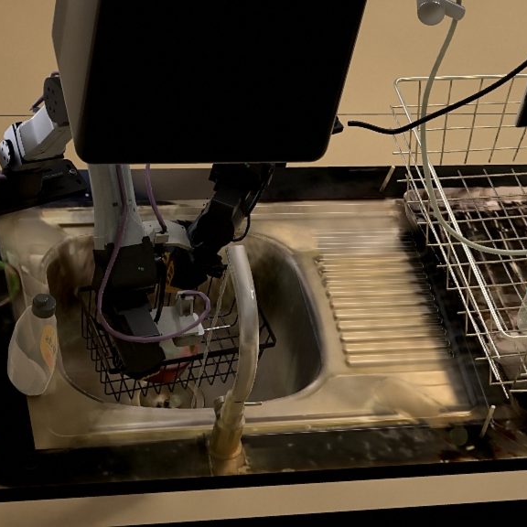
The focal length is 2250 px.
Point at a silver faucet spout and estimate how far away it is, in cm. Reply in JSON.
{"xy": [252, 331], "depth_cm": 303.2}
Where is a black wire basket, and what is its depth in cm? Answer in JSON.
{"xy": [82, 289], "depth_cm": 334.3}
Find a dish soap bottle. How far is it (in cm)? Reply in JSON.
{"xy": [40, 351], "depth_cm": 307.5}
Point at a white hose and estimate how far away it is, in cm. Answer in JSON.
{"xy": [435, 209], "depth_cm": 292.2}
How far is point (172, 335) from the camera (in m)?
3.045
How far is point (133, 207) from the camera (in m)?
3.057
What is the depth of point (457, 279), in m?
3.506
